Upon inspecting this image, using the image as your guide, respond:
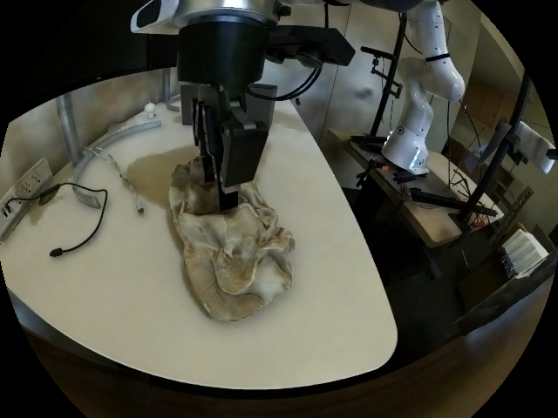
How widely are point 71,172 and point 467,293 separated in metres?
2.161

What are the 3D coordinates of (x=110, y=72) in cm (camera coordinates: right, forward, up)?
(-39.3, 25.1, 31.8)

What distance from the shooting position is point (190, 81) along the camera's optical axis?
0.111m

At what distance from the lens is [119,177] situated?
297 mm

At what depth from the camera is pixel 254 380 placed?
123 millimetres

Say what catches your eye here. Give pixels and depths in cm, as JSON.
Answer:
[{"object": "cream clothes", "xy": [238, 255], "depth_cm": 18.3}]

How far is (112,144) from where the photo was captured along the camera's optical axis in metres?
0.403

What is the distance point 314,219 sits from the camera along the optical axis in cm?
29.2

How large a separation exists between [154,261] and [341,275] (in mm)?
226

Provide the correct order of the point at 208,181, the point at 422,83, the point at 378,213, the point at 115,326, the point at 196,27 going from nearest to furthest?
1. the point at 196,27
2. the point at 115,326
3. the point at 208,181
4. the point at 422,83
5. the point at 378,213

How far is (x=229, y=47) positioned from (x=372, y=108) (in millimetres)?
1672

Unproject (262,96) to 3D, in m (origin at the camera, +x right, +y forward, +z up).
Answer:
(-0.024, 0.258, 0.169)

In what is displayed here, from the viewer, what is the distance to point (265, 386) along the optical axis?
120 mm

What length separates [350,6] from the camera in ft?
2.580

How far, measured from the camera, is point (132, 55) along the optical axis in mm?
316

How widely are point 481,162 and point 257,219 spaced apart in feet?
2.030

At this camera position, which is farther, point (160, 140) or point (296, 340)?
point (160, 140)

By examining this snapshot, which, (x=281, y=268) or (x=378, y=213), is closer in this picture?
(x=281, y=268)
